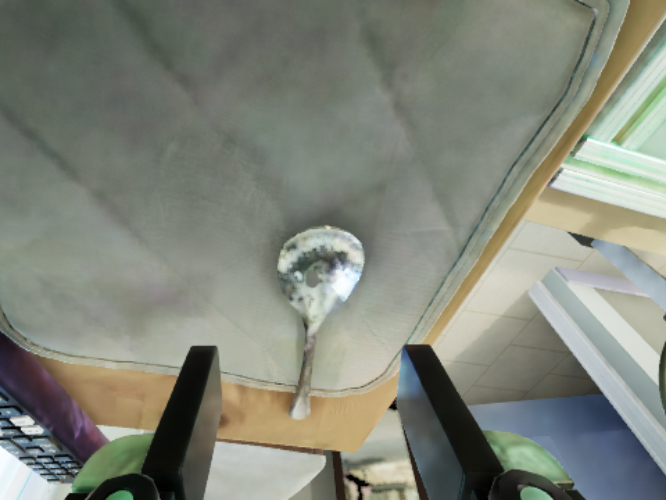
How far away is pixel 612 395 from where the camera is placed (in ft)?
3.786

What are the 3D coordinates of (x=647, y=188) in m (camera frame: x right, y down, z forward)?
(0.227, -0.045, 0.294)

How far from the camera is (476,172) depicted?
13.5cm

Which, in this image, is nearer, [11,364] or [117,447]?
[117,447]

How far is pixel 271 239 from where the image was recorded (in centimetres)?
14.5

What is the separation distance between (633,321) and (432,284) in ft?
4.827

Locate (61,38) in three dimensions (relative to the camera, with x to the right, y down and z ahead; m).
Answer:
(-0.077, -0.060, 0.094)

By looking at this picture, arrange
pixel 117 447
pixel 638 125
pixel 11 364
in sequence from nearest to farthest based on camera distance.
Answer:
pixel 117 447, pixel 11 364, pixel 638 125

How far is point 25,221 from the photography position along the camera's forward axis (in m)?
0.128

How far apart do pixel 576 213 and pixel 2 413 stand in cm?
42.7

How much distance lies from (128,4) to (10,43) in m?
0.036

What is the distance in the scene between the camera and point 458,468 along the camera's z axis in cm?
6.8

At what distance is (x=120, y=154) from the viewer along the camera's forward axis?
0.385 ft

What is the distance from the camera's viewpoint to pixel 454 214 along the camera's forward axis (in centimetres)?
14.6

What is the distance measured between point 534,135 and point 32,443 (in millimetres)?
300

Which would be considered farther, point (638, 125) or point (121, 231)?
point (638, 125)

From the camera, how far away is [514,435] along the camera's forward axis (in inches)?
3.02
